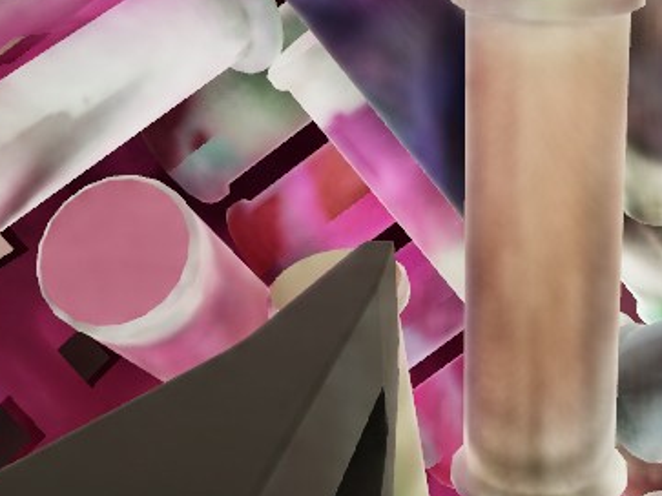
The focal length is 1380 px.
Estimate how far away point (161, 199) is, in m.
0.14
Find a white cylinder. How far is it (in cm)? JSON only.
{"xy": [37, 132], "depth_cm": 14.0}
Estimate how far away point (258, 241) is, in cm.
17.5
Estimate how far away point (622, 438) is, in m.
0.16
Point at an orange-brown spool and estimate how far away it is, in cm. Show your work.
Location: (529, 137)
Endpoints: (465, 243), (621, 243)
Apparent size = 621 - 465 = 156 px
Real size ≈ 1.5 cm
Distance = focal length · real size / apparent size = 1380 · 1.5 / 156 = 13.3 cm
